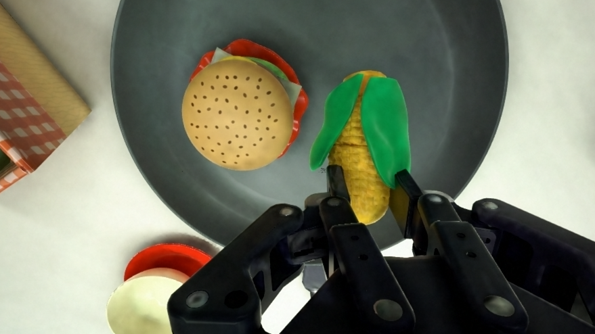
Figure out whether the toy hamburger at (246, 110) lies left or right of the hand.
Left, judging by the image.

The red checkered basket at (21, 101), left of the hand or right of it?
Confirmed: left.

